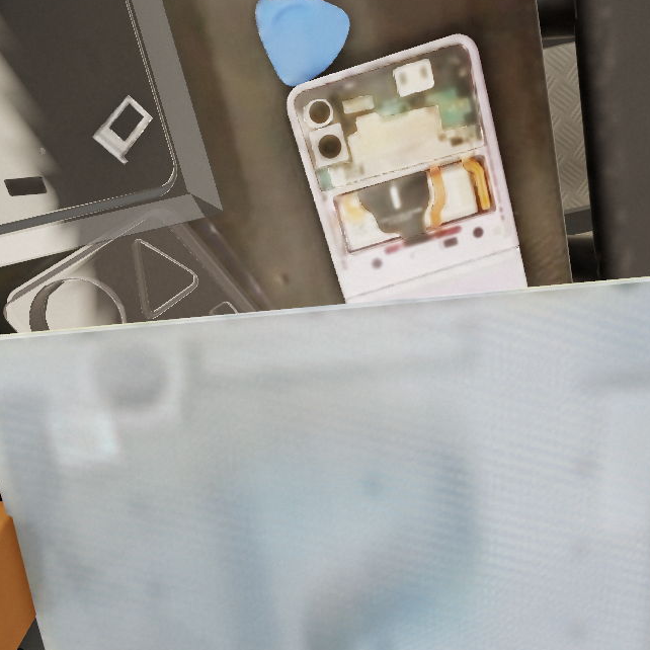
The blue opening pick at column 306, row 53 appears at a camera distance of 22.5 centimetres.
The estimated depth of the shallow rectangular tray at column 54, row 97 from the camera is 22.9 centimetres.
From the folding phone at column 405, row 116 to the blue opening pick at column 306, row 53 it is 4.3 centimetres.
The camera sees the folding phone at column 405, row 116 at a depth of 22.8 centimetres.
Of the spot at column 627, row 438 and the spot at column 396, row 267, the one in front from the camera's view is the spot at column 627, row 438.
Relative to the camera, the small silver sim tray at column 115, row 146 is deeper than the spot at column 19, row 553 by 17.0 centimetres.
Looking through the camera, the small dark rectangle at column 17, row 185 is about 23.6 centimetres away.
